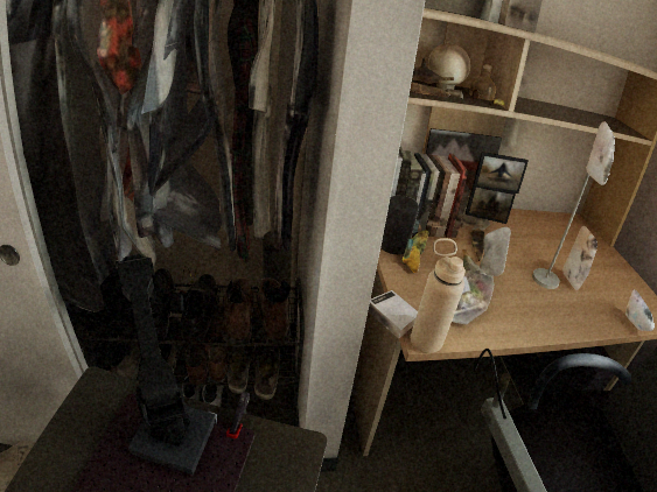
What depth would a depth sensor at the camera report for the long black coat @ <54, 173>? No need to be exact. Use a full sentence.
Answer:
The long black coat @ <54, 173> is at a depth of 89 cm.
What depth would a depth sensor at the camera report for the shoe rack @ <301, 317>? No need to be exact. Use a full sentence.
Answer:
The shoe rack @ <301, 317> is at a depth of 140 cm.
What depth would a depth sensor at the camera report for the slate shirt @ <198, 8>? No need to be exact. Use a full sentence.
Answer:
The slate shirt @ <198, 8> is at a depth of 85 cm.
What depth would a depth sensor at the camera report for the hanging garment @ <138, 117>? No need to be exact. Use a full sentence.
Answer:
The hanging garment @ <138, 117> is at a depth of 96 cm.
What depth would a depth sensor at the camera report for the black patterned shirt @ <243, 231>? No need to be exact. Use a full sentence.
Answer:
The black patterned shirt @ <243, 231> is at a depth of 121 cm.
What depth would a depth sensor at the camera report for the orange patterned shirt @ <119, 61>? No need to be exact. Use a full sentence.
Answer:
The orange patterned shirt @ <119, 61> is at a depth of 87 cm.
